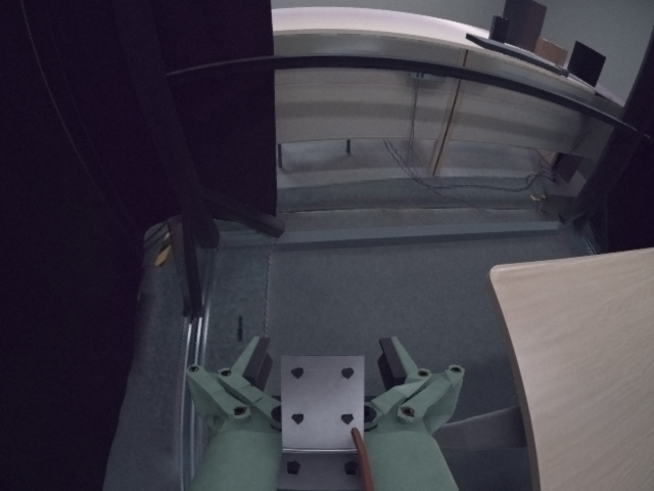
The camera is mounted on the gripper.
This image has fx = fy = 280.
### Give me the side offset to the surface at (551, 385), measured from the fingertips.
Right by 26.9 cm.

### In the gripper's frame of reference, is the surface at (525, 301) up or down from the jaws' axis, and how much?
Down by 1.5 cm.

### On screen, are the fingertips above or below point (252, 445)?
Above.

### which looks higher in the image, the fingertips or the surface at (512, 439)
The fingertips.

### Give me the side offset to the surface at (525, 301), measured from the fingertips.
Right by 26.5 cm.

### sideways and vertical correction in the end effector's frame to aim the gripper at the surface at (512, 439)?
Right by 26.7 cm, down by 21.2 cm.

